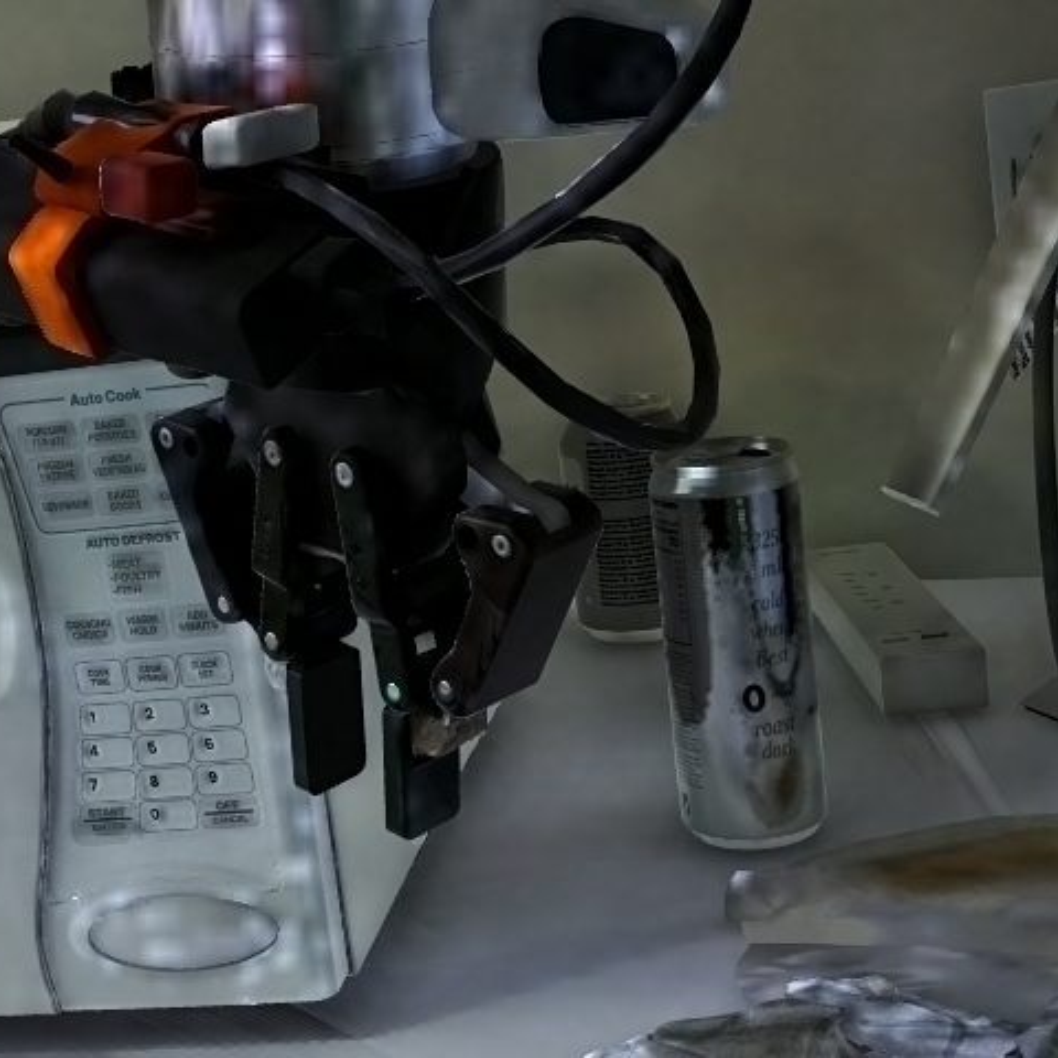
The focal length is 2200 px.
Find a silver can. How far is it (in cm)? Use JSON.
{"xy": [746, 635], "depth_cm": 83.5}
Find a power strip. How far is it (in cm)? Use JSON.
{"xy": [869, 583], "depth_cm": 110.0}
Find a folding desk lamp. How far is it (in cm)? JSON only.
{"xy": [951, 389], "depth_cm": 87.1}
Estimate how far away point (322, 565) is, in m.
0.569
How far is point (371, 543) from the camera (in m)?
0.531
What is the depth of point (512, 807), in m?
0.942
